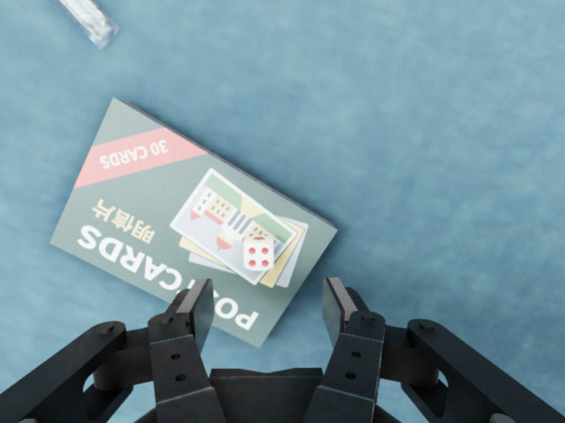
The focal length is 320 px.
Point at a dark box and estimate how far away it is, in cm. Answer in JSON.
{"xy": [194, 223], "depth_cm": 18.9}
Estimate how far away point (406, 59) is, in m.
0.184
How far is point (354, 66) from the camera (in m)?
0.184
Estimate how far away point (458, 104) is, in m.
0.190
